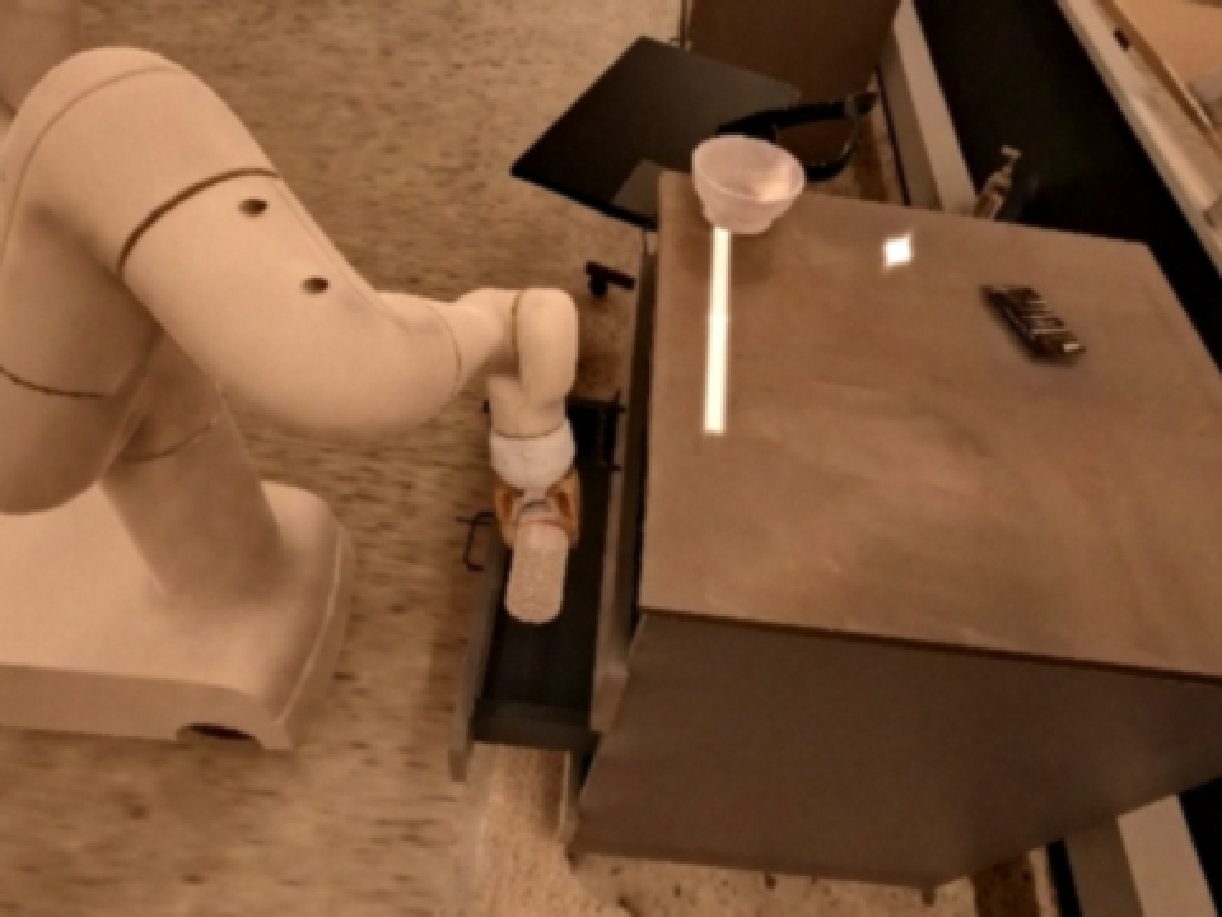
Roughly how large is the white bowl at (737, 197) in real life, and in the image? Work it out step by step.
Physical size ~ 12.8 cm
Edge pixels: (695, 184), (804, 184)
Apparent size = 804 - 695 = 109 px
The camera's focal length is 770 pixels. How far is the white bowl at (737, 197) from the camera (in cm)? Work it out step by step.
Depth = focal length * physical size / apparent size = 770 * 12.8 / 109 = 90.4 cm
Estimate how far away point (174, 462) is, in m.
0.85
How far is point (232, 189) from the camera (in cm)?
39.2
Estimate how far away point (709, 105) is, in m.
1.47
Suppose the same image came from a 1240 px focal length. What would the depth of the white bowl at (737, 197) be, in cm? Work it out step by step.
Depth = focal length * physical size / apparent size = 1240 * 12.8 / 109 = 145.6 cm
